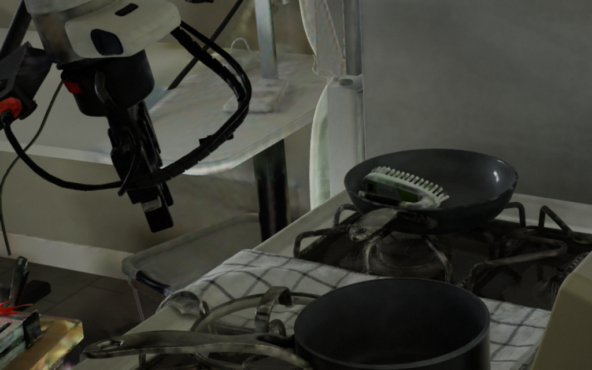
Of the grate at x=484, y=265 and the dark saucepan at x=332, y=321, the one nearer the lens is the dark saucepan.
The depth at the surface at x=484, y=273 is 1.40 m.
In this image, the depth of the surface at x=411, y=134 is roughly 1.70 m.
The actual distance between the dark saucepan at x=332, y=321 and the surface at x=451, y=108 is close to 0.61 m.
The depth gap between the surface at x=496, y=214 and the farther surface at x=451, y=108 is 0.22 m.
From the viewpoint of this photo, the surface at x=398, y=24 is 1.65 m away.
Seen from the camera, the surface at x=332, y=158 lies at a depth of 1.78 m.
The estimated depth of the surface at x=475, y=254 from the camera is 1.51 m.
